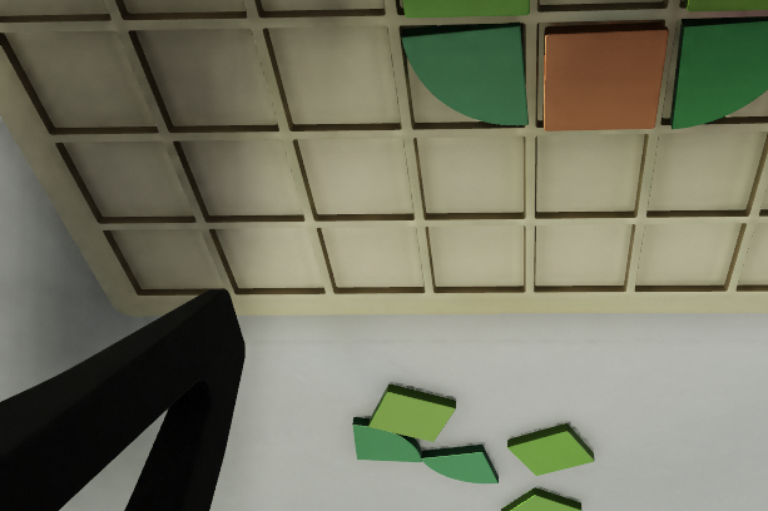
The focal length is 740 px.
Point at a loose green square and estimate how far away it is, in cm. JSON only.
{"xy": [541, 452], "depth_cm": 28.7}
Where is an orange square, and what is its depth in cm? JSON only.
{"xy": [632, 63], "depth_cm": 15.9}
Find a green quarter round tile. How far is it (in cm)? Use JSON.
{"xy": [495, 67], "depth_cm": 16.1}
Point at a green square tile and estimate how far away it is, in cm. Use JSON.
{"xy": [550, 505], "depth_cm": 31.8}
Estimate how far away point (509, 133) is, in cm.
17.5
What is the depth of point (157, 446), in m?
0.106
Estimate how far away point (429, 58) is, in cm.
15.9
